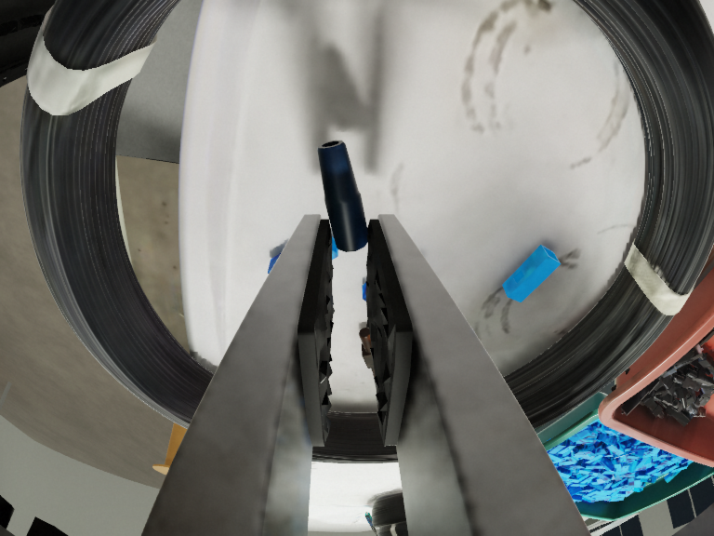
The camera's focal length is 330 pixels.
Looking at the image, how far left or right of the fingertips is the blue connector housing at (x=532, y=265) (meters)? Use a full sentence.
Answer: The lateral shift required before the jaws line up with the blue connector housing at (x=532, y=265) is 0.076 meters to the right.
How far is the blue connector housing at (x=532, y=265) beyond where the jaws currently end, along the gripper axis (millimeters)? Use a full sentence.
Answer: Counting only the direction the gripper points, the blue connector housing at (x=532, y=265) is ahead of the jaw tips by 37 millimeters.
